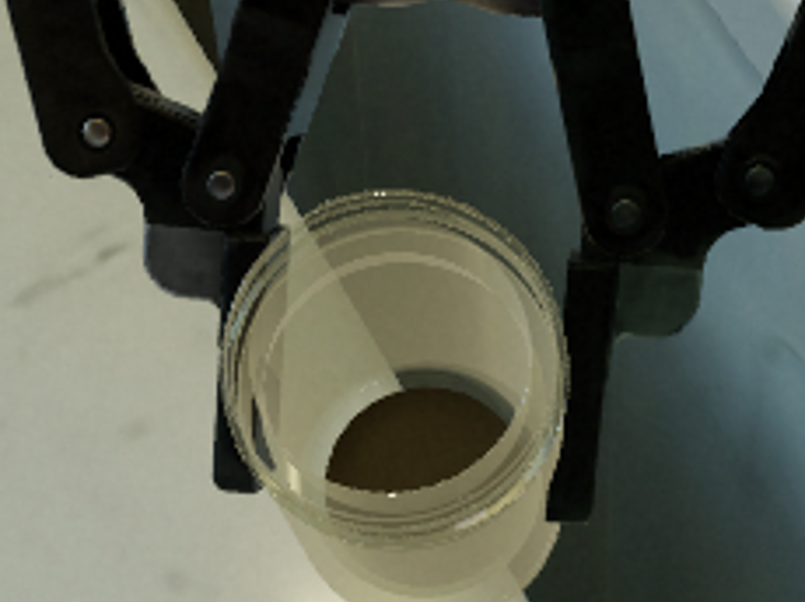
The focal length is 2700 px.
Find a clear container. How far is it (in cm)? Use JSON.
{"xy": [418, 309], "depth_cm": 40.0}
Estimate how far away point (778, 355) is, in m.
0.669
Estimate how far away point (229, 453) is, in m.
0.387
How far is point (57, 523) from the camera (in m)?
0.616
